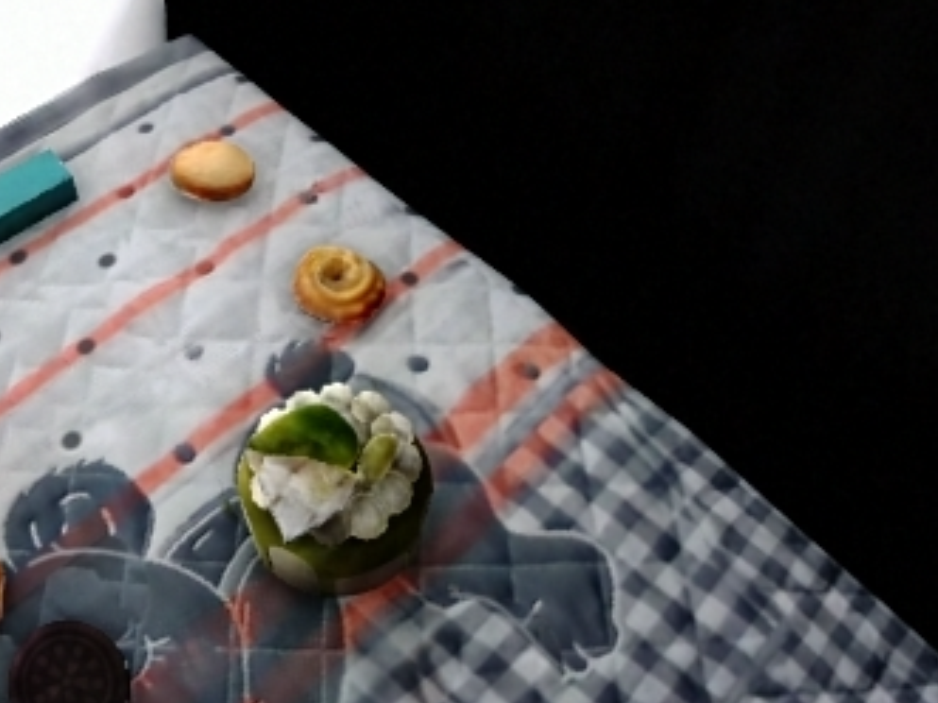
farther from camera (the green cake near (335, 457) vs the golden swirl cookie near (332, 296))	The golden swirl cookie.
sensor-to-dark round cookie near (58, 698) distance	0.252 m.
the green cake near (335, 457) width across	0.066 m.
